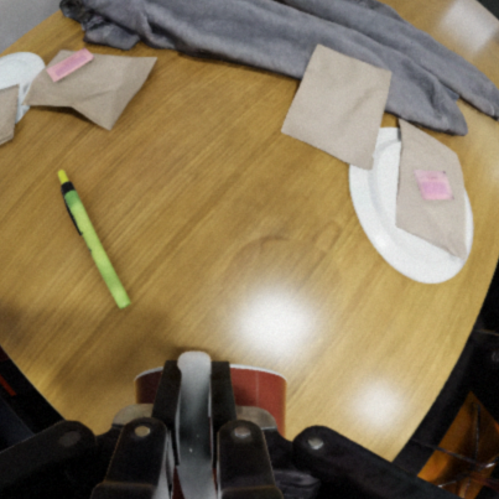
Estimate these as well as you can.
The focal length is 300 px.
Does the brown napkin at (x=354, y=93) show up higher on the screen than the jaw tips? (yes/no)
Yes
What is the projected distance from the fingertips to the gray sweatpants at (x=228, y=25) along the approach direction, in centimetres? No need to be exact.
24 centimetres
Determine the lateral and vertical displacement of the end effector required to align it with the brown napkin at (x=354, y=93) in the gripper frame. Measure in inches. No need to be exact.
Right: 7 inches and up: 8 inches
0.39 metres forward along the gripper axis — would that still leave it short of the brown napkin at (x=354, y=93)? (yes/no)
No
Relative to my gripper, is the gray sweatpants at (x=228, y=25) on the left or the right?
Right
